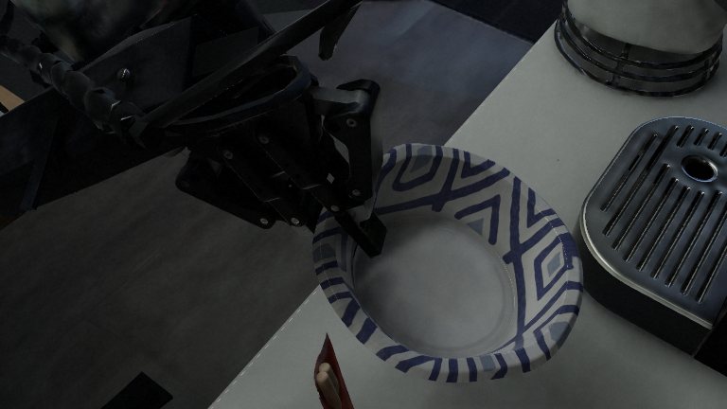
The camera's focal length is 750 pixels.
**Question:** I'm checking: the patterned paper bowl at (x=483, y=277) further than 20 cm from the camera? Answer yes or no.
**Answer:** Yes.

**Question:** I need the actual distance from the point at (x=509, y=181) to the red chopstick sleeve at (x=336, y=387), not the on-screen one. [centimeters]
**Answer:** Roughly 22.8 cm.

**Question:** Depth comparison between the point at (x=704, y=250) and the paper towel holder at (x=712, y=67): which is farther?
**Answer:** The paper towel holder at (x=712, y=67).

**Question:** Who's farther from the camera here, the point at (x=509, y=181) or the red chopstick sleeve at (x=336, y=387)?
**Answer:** The point at (x=509, y=181).

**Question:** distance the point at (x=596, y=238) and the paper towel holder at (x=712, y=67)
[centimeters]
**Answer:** Roughly 31.1 cm.

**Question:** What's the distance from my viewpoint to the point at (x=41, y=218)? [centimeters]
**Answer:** Roughly 170.6 cm.

